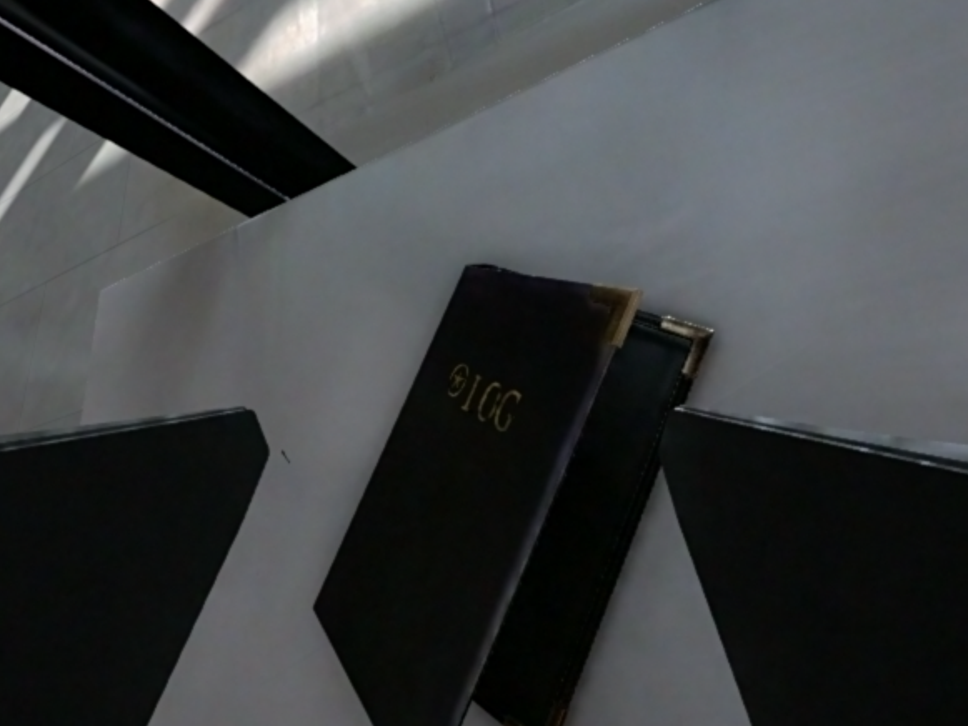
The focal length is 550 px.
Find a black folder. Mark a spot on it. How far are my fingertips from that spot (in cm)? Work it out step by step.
Where the fingertips would meet: pixel (462, 429), depth ≈ 9.4 cm
Black folder: pixel (470, 608), depth ≈ 23.0 cm
Forward = object depth - fingertip depth = 23.0 - 9.4 = 13.6 cm
Right of the fingertips ≈ -0.5 cm
Down from the fingertips ≈ 10.0 cm
Distance = √(forward² + right² + down²) = √(13.6² + (-0.5)² + 10.0²) = 16.9 cm
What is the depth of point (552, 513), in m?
0.293
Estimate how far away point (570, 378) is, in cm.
23.8
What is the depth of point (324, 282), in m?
0.426
